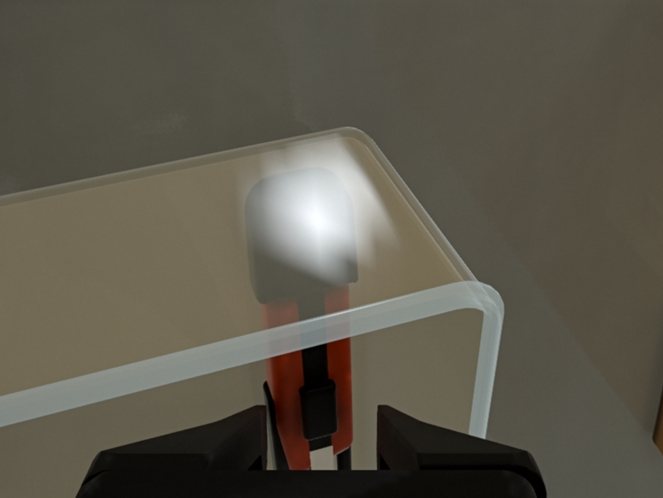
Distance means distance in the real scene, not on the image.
1. How far from the point at [161, 459] is the point at [252, 424]?
4.9 cm
2. How far back from the lens is the point at [161, 459]?
14.4 cm
3. depth of the point at [326, 401] relative to the point at [168, 445], how much more
6.1 cm
4. is the point at [252, 424] closer than 40 cm to the camera
Answer yes or no.
Yes
5. Could you check which is nearer to the camera, the point at [276, 450] or the point at [430, 462]?
The point at [430, 462]
6. The point at [335, 393] — depth?
21.5 cm
